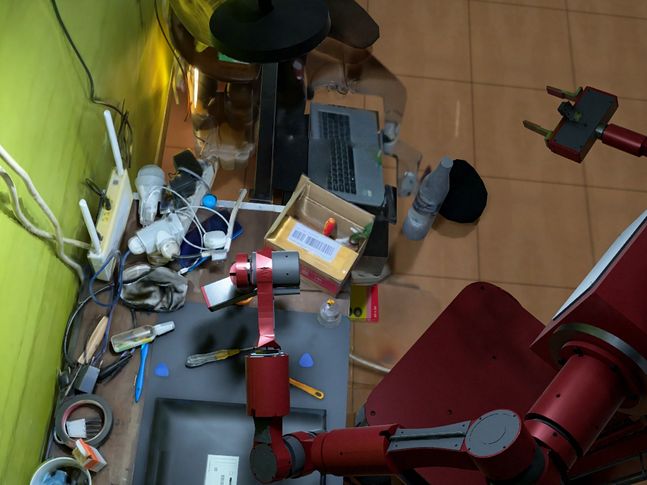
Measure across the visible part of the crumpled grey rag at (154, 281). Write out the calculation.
True size ≈ 9.1 cm
Edges: (151, 309), (156, 265)
Size in pixels = √((156 - 151)² + (309 - 265)²) = 44 px
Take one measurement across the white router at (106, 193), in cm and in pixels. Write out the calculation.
True size ≈ 9.2 cm
Edges: (90, 189), (132, 201)
Size in pixels = √((132 - 90)² + (201 - 189)²) = 44 px
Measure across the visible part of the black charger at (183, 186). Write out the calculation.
True size ≈ 5.5 cm
Edges: (176, 176), (189, 196)
Size in pixels = √((189 - 176)² + (196 - 176)²) = 24 px
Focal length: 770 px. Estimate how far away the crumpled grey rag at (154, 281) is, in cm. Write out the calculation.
Distance from the camera = focal length · true size / size in pixels = 770 · 9.1 / 44 = 159.2 cm
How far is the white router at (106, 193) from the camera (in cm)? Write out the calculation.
Distance from the camera = focal length · true size / size in pixels = 770 · 9.2 / 44 = 161.0 cm
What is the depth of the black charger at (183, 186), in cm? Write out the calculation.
Distance from the camera = focal length · true size / size in pixels = 770 · 5.5 / 24 = 176.5 cm
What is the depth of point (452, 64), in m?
2.87
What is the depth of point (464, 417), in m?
1.97
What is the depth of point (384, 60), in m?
2.85
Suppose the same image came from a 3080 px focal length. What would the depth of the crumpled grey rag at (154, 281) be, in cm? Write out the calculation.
Distance from the camera = focal length · true size / size in pixels = 3080 · 9.1 / 44 = 637.0 cm
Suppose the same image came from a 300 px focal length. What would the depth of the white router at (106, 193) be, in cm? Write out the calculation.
Distance from the camera = focal length · true size / size in pixels = 300 · 9.2 / 44 = 62.7 cm
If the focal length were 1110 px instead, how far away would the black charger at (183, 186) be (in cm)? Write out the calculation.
Distance from the camera = focal length · true size / size in pixels = 1110 · 5.5 / 24 = 254.4 cm
